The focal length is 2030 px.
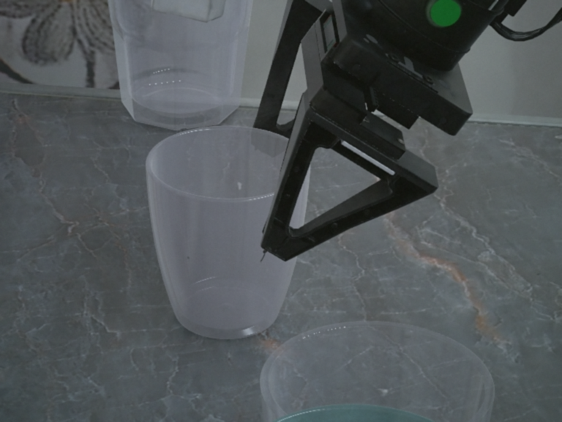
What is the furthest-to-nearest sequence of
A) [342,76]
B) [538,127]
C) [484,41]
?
[484,41] > [538,127] > [342,76]

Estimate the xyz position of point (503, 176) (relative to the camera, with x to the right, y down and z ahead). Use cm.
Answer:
(11.8, -1.8, 108.0)

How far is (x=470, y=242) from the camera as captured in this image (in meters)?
1.017

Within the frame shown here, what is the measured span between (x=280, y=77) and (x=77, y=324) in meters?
0.149

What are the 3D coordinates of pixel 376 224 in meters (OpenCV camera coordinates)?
(0.048, 0.007, 1.031)

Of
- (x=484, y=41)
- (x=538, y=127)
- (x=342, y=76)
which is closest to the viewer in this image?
(x=342, y=76)

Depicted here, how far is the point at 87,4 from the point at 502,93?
25.8 cm

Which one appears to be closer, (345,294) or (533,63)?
(345,294)

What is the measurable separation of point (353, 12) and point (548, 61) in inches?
15.02

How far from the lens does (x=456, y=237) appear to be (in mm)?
1021

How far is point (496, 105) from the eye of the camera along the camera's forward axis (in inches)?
48.79

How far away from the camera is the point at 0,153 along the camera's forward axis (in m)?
1.091

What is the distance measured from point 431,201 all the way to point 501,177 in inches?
1.92

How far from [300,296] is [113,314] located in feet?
0.294

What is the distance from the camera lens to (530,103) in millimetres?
1237

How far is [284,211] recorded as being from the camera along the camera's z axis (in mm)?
872

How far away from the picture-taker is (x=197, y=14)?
0.862 metres

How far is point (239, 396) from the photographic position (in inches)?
35.05

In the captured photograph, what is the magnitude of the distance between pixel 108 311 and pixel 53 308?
0.026 metres

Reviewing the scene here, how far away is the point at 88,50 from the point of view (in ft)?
4.094

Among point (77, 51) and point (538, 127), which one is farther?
point (77, 51)

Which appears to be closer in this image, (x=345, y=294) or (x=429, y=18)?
(x=429, y=18)

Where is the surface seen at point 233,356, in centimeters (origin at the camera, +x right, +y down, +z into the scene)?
(-2.1, 6.6, 91.9)
